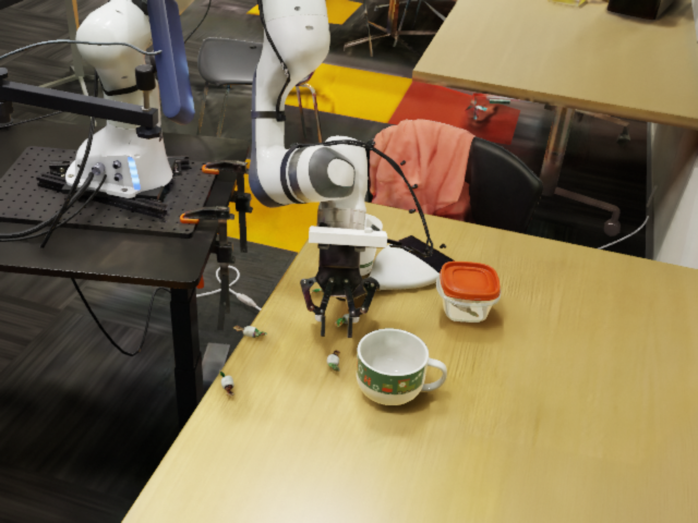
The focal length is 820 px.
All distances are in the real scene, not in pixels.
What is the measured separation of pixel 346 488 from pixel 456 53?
190.3cm

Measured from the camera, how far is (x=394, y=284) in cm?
166.3

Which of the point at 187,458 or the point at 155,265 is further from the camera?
the point at 155,265

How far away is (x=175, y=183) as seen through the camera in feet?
6.048

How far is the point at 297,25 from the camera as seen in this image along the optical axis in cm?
134.8

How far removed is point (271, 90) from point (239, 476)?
0.646 metres

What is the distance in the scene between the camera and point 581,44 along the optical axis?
296.5 cm

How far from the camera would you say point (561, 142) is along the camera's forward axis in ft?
10.257

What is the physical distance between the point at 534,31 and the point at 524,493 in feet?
7.203

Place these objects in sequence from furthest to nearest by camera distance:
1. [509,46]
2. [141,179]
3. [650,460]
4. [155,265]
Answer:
1. [509,46]
2. [141,179]
3. [155,265]
4. [650,460]

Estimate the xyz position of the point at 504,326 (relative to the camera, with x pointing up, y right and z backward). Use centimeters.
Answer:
(-12.6, 30.2, -160.1)

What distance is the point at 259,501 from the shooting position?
48.09 inches

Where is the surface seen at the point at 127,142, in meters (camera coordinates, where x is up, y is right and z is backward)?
(0.246, -0.457, -1.696)

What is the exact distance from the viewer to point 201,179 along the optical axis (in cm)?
186.6

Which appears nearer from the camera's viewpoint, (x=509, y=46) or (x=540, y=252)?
(x=540, y=252)

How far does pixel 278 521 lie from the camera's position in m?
1.195

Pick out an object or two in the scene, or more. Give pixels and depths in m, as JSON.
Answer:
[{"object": "white green patterned mug", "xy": [404, 377], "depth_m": 1.340}, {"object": "clear plastic container", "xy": [464, 311], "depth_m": 1.566}, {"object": "red lid", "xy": [472, 287], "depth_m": 1.566}]

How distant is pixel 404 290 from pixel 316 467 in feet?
1.653
